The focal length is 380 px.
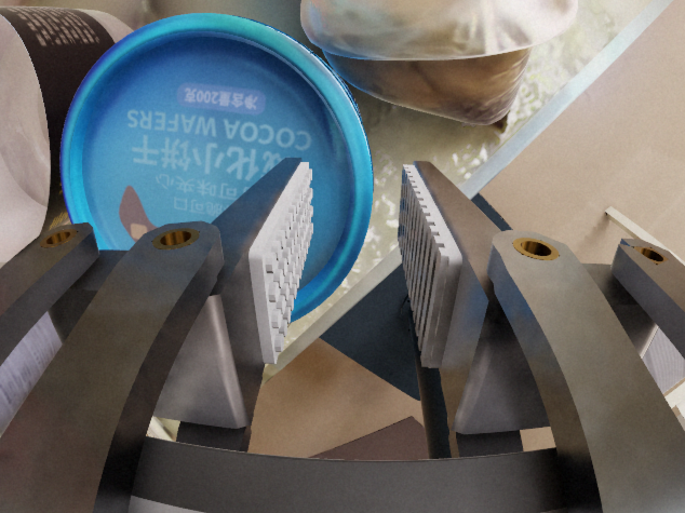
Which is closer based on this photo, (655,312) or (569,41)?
(655,312)

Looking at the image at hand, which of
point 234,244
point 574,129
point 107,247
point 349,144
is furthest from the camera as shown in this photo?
point 574,129

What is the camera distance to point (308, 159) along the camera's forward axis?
0.377ft

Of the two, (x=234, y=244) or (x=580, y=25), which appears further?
(x=580, y=25)

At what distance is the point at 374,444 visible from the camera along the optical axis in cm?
157.8

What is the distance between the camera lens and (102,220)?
128 mm

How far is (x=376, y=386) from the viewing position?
1400 millimetres

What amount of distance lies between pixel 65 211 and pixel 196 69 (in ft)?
0.395

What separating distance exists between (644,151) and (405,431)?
56.54 inches

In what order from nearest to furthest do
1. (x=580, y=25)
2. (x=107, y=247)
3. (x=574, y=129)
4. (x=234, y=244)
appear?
1. (x=234, y=244)
2. (x=107, y=247)
3. (x=580, y=25)
4. (x=574, y=129)

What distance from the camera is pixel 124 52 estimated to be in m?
0.092

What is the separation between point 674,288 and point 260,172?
0.111 meters

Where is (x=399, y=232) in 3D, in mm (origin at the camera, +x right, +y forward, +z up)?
(16, 105, 7)

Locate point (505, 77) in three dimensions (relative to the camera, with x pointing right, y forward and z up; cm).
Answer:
(7.2, 14.7, 8.1)

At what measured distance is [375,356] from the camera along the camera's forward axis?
986 millimetres

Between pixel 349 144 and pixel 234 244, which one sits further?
pixel 349 144

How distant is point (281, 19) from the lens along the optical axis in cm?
19.9

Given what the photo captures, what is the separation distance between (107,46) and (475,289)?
0.220 meters

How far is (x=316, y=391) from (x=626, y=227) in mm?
1245

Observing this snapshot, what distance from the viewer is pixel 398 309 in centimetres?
91.1

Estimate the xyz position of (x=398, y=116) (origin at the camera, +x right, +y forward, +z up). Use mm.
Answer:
(34, 225, 88)

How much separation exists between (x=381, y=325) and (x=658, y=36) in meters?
1.228

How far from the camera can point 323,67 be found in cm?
9.6
